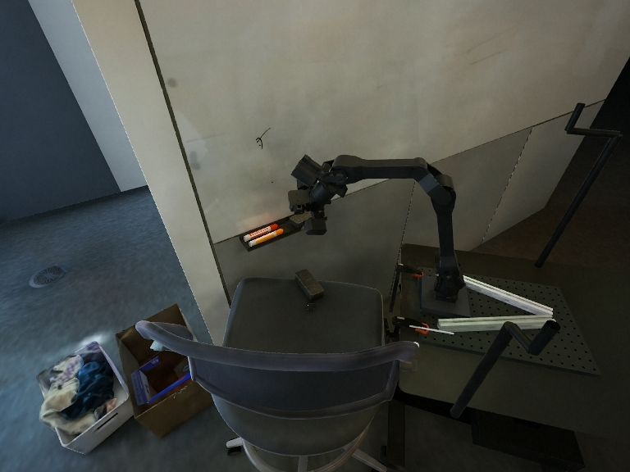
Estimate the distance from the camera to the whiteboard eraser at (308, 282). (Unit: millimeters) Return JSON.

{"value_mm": 1025}

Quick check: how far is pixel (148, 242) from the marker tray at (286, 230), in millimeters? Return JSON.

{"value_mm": 1821}

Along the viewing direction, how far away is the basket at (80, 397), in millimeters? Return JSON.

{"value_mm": 1322}

